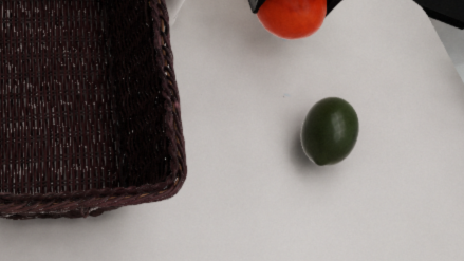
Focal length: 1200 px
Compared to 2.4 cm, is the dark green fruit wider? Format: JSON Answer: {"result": true}
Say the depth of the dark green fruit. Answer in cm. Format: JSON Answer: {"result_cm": 120}
